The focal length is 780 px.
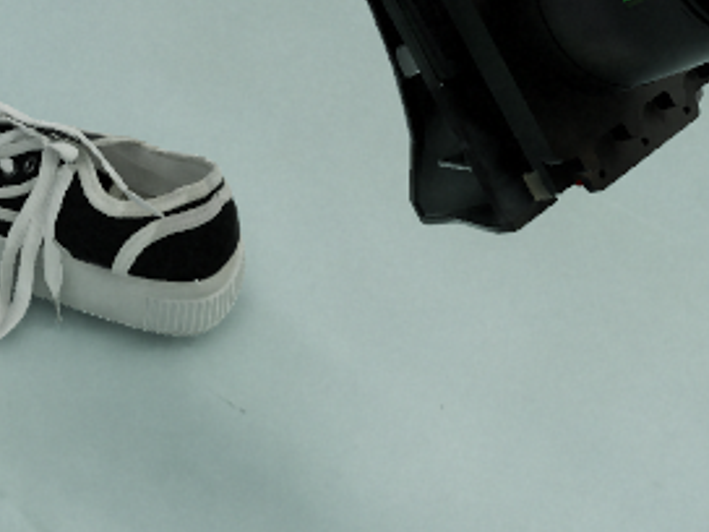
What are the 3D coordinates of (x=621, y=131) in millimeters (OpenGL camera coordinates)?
(76, 39, -248)

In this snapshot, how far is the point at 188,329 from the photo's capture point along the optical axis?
433 millimetres

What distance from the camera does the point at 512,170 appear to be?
25.7cm

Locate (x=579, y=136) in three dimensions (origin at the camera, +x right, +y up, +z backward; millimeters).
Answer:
(62, 36, -238)

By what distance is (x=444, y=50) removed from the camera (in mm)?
242

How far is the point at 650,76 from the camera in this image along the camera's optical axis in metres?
0.225

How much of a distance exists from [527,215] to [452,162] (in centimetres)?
3.6

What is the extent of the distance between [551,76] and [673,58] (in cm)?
3.3

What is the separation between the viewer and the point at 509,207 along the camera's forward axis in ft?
0.834

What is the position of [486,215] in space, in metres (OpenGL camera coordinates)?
(0.043, 0.017, -0.279)

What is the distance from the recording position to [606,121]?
243 millimetres

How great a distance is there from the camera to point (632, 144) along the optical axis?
0.836 ft

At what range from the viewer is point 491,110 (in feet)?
0.835

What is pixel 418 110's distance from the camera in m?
0.286
